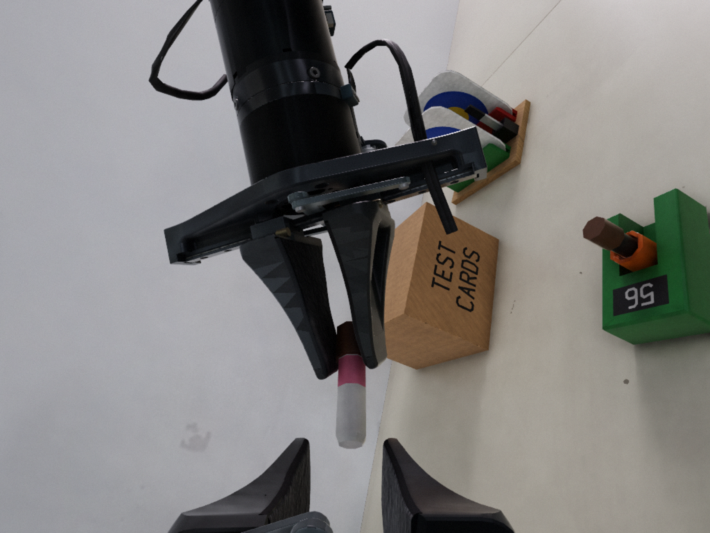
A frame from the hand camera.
The distance of the vial at column 348, row 419 from pixel column 204, row 386 is about three hundred eighty-three millimetres.
Measured from the camera, the farther of pixel column 489, row 53 and the vial at column 348, row 419 is pixel column 489, row 53.
From the camera, pixel column 204, row 386 is more distant than pixel column 674, row 329 by two hundred forty-eight millimetres.
The segment joining pixel column 308, row 423 and pixel column 389, row 30 has a length of eight hundred fifty-seven millimetres.
The z-distance from the camera to pixel column 389, row 30 is nine hundred sixty millimetres.
